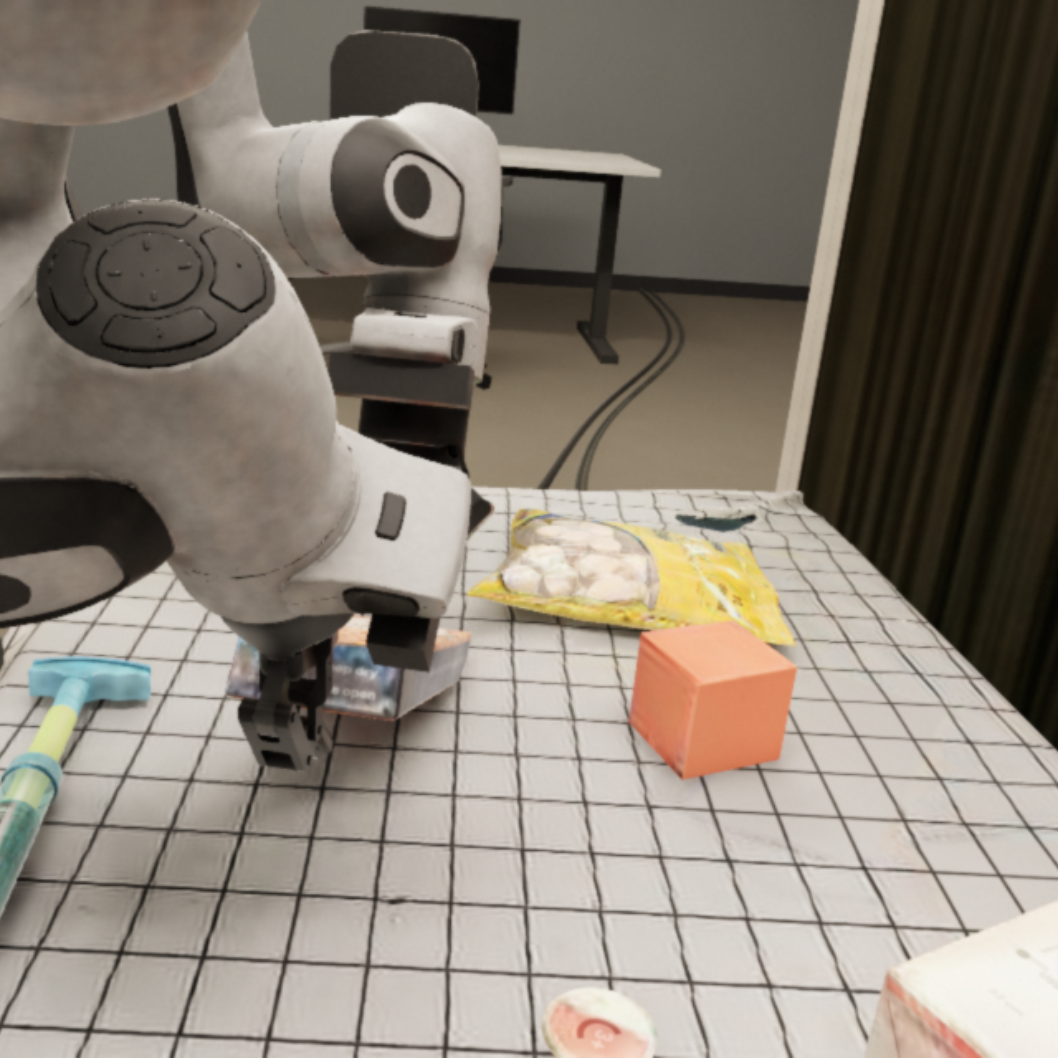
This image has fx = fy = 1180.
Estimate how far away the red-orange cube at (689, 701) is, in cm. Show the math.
Physical size ≈ 10.5 cm
Edge pixels: (630, 710), (793, 688)
Size in pixels = sqrt((793 - 630)^2 + (710 - 688)^2) = 164 px
Depth = focal length * physical size / size in pixels = 1180 * 10.5 / 164 = 75.5 cm
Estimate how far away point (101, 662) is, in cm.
74.4
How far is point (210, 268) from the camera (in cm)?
36.8
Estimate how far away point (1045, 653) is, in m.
1.30
